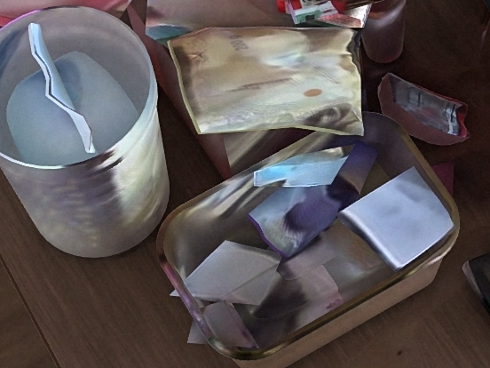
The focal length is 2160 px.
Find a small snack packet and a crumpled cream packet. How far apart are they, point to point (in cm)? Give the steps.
Small snack packet: pixel (411, 113), depth ~ 210.1 cm
Crumpled cream packet: pixel (311, 59), depth ~ 200.8 cm
Offset across the image ~ 10.4 cm
Depth offset = 210.1 - 200.8 = 9.3 cm
Straight-line distance = sqrt(offset across the image**2 + depth offset**2) = sqrt(10.4**2 + 9.3**2) = 14.0 cm
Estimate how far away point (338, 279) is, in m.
1.99
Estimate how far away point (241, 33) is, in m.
2.02
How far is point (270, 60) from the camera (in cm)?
200.7
